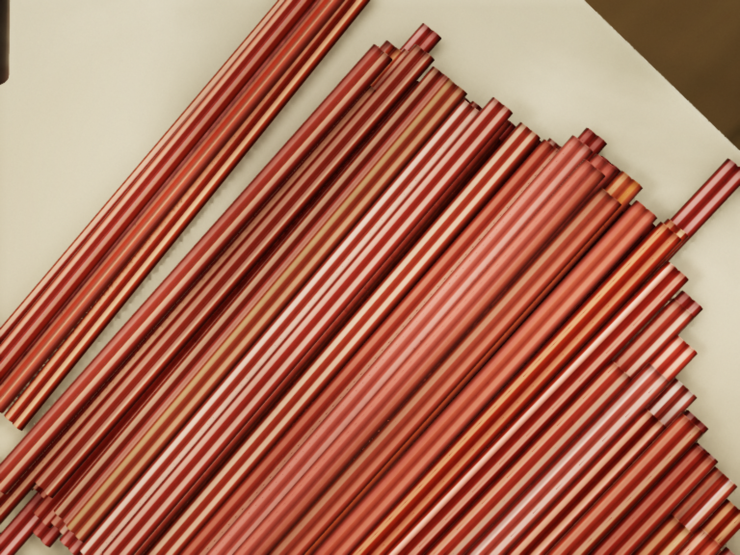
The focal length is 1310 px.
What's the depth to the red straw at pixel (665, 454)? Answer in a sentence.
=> Seen from the camera, the red straw at pixel (665, 454) lies at a depth of 26.1 centimetres.
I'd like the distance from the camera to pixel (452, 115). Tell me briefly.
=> Pixel (452, 115) lies at roughly 28.7 centimetres from the camera.
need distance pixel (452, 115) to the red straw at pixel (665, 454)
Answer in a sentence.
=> The distance separating pixel (452, 115) and the red straw at pixel (665, 454) is roughly 8.6 centimetres.
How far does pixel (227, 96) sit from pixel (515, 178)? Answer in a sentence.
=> A string stretched from pixel (515, 178) to pixel (227, 96) would measure 7.1 centimetres.
